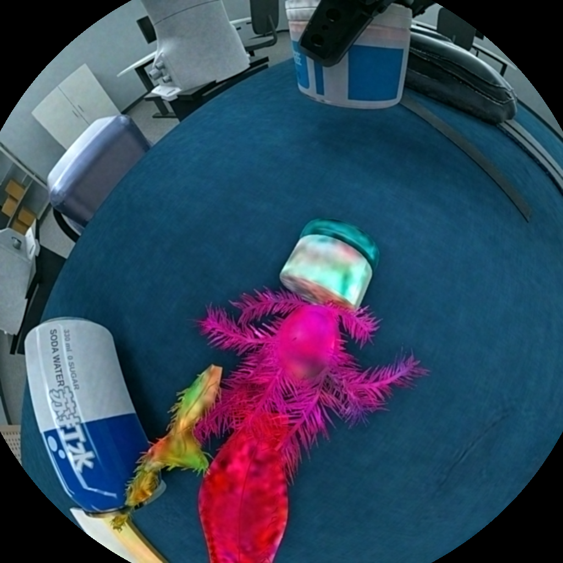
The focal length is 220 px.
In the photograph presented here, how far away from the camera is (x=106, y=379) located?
0.263 ft

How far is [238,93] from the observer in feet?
0.667

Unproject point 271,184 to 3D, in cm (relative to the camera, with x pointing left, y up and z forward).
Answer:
(0.7, 6.6, 13.9)

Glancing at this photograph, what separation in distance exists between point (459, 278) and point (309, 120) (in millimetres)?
175

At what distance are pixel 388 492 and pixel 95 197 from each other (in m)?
0.502

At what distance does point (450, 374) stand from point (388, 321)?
0.160 feet

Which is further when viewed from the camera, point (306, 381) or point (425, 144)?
point (425, 144)

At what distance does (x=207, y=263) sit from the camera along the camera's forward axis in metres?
0.127

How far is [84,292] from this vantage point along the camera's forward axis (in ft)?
0.460

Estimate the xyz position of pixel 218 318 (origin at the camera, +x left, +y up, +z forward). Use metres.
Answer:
(0.034, -0.020, 0.115)

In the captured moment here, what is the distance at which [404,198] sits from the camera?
0.122 meters

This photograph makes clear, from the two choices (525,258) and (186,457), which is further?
(525,258)

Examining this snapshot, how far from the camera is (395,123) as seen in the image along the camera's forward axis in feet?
0.486

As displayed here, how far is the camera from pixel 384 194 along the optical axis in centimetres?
12.5

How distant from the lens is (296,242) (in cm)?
12.2

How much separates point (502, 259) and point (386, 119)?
6.24 inches
